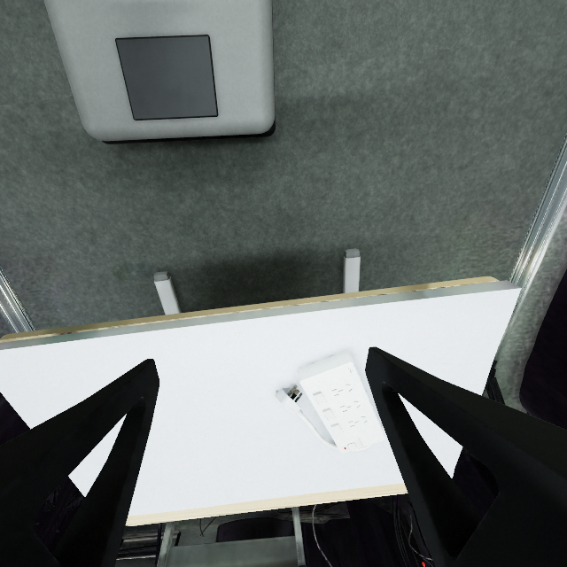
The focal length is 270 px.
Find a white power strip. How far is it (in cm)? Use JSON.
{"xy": [337, 401], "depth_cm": 44.2}
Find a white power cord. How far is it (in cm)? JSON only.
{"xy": [283, 399], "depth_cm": 43.0}
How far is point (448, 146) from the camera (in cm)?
89.1
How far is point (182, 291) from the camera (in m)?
1.083
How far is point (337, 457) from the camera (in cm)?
55.9
